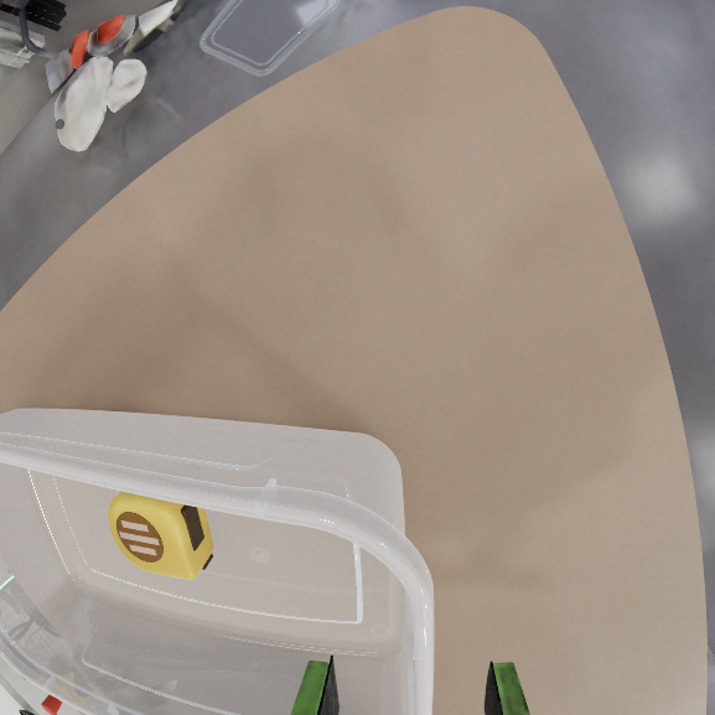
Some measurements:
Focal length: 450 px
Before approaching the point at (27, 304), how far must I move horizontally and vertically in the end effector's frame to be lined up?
left by 26 cm / up by 14 cm
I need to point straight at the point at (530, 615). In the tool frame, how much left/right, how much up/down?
right by 8 cm / down by 7 cm
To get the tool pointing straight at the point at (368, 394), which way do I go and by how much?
left by 2 cm / up by 8 cm
